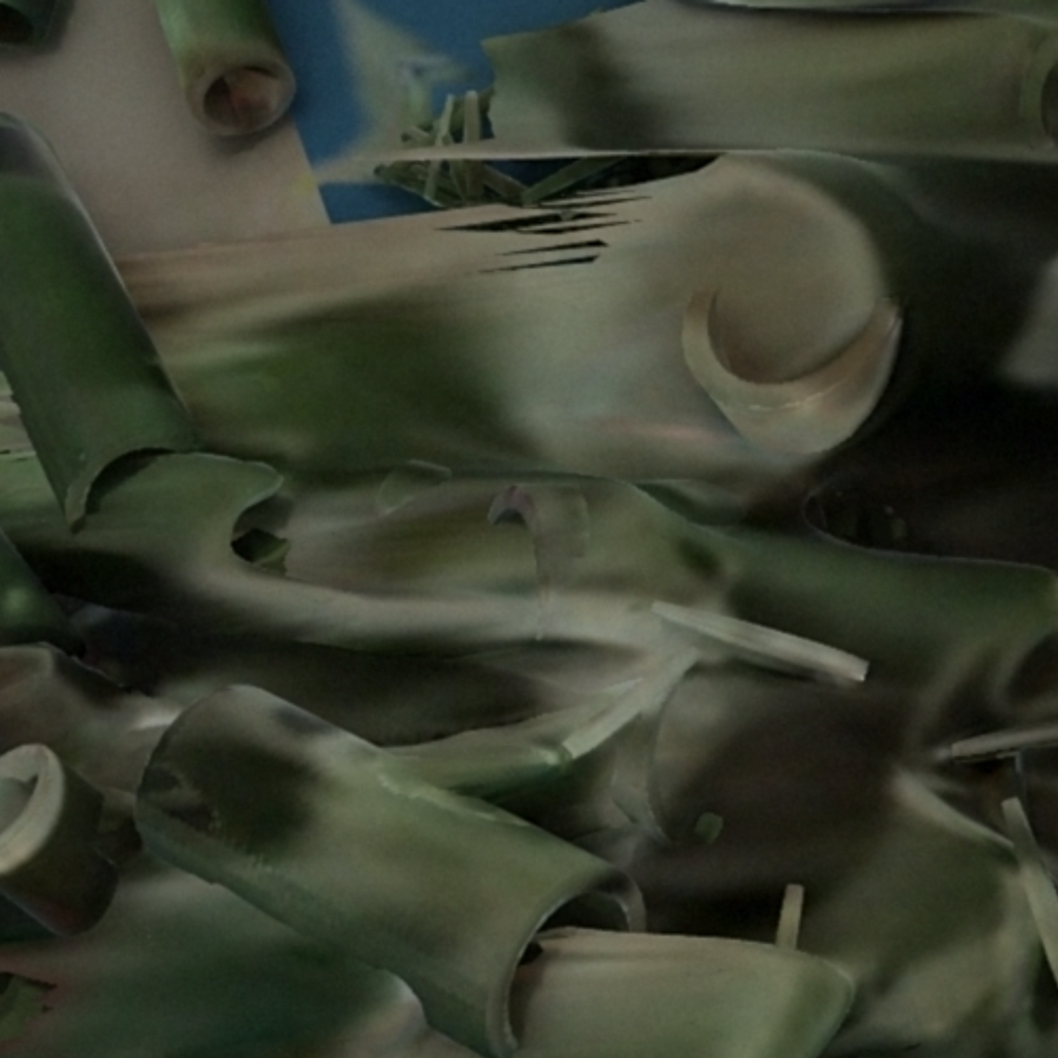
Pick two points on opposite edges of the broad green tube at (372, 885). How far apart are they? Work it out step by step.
Physical size ≈ 2.5 cm
Opposite edges: (335, 952), (430, 785)
Size in the image = √((430 - 335)² + (952 - 785)²) = 192 px
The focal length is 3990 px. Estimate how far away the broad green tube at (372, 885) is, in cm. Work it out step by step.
Depth = focal length × physical size / size in the image = 3990 × 2.5 / 192 = 52.0 cm
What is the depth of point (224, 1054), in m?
0.539
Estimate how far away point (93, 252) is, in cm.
63.6
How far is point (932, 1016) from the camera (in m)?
0.495
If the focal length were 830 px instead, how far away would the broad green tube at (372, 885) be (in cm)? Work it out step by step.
Depth = focal length × physical size / size in the image = 830 × 2.5 / 192 = 10.8 cm
